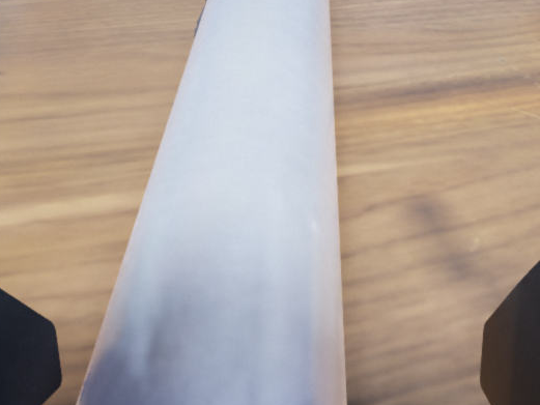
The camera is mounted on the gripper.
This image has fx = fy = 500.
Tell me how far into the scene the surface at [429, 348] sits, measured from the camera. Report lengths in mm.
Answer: 119 mm
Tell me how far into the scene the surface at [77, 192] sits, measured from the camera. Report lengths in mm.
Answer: 164 mm
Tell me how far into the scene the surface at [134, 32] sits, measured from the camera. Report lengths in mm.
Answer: 236 mm
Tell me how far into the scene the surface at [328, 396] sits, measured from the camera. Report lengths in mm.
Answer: 77 mm
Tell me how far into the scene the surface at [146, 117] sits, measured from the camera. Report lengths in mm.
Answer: 191 mm
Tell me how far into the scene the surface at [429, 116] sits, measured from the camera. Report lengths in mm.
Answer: 186 mm
